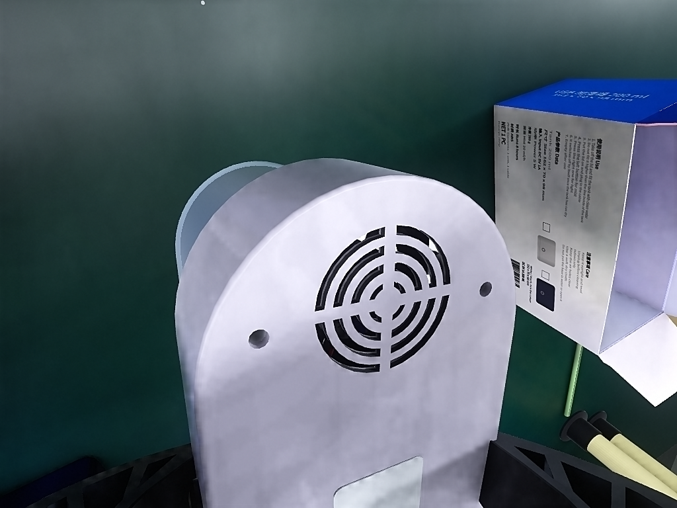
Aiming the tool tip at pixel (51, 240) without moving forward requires 14.7cm left and 5.7cm up.
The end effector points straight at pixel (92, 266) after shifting 13.3cm left and 4.3cm up.
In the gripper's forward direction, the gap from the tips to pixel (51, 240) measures 10.1cm.
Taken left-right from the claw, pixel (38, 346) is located 16.6cm left.
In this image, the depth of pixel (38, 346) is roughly 22.3cm.
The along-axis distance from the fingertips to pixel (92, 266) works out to 11.3cm.
